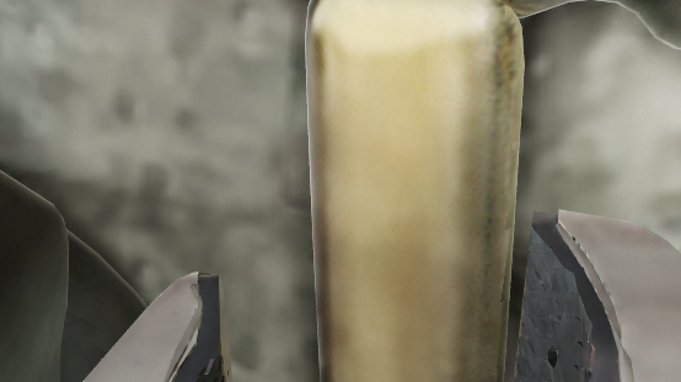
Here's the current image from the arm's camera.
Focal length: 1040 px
- distance gripper fingertips→point (272, 307)?
- The fingertips are 3.3 cm from point (272, 307).
